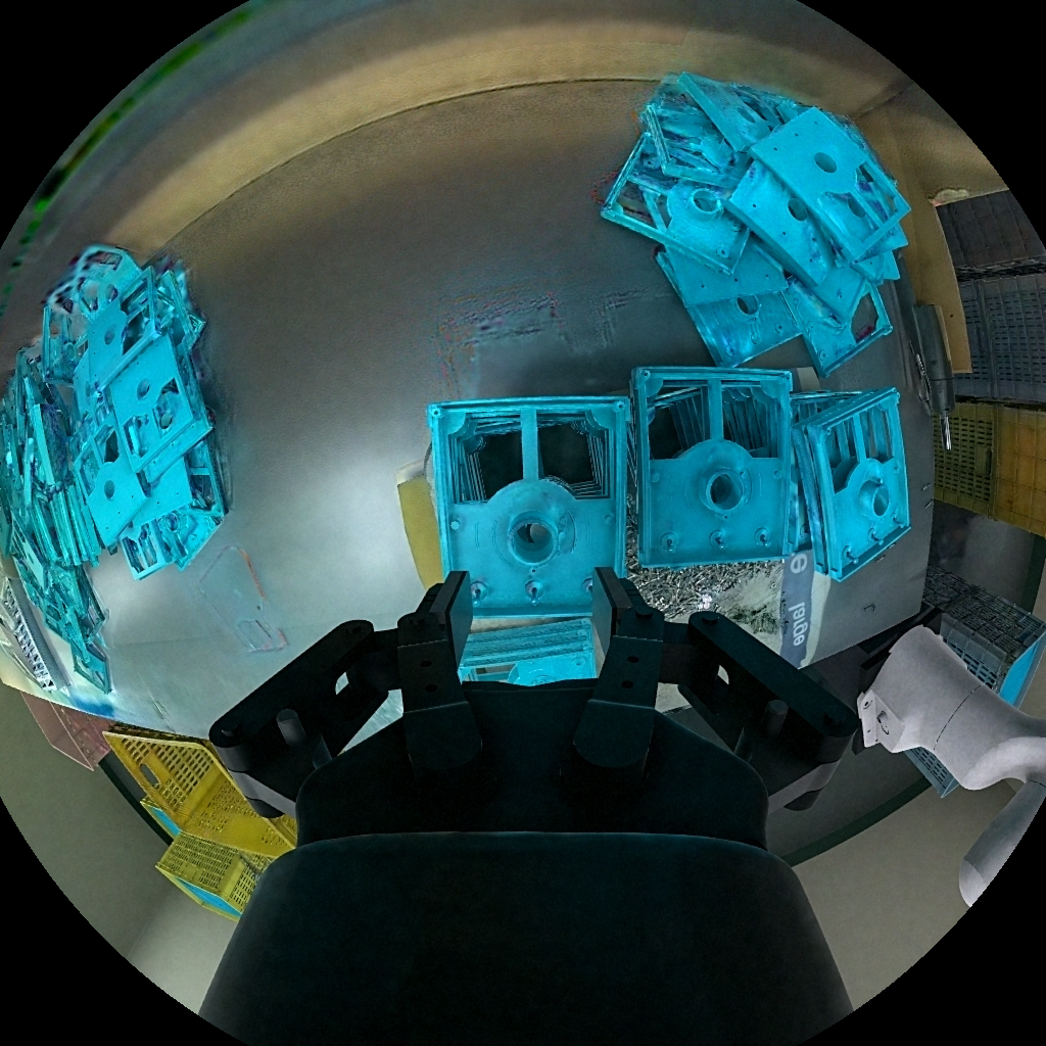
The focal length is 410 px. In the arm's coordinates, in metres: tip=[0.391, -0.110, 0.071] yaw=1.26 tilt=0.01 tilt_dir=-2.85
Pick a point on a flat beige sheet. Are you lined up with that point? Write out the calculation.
Flat beige sheet: pixel (814, 585)
Going straight down, the gripper lands at: (532, 513)
Error right in the picture ≈ 0.285 m
Error up in the picture ≈ -0.094 m
Picture right, in the arm's axes = (cos(yaw), sin(yaw)) = (cos(1.26), sin(1.26)) = (0.306, 0.952)
Picture up, in the arm's axes = (-sin(yaw), cos(yaw)) = (-0.952, 0.306)
Move = error right × picture right + error up × picture up = 0.285 × (0.306, 0.952) + (-0.094) × (-0.952, 0.306) = (0.177, 0.243) m
Target = tip + move = (0.391, -0.110) + (0.177, 0.243) = (0.568, 0.133) m
Length of the move = √(0.177² + 0.243²) = 0.301 m
Lined up (within 0.02 m)? 0.301 ≥ 0.02, so no
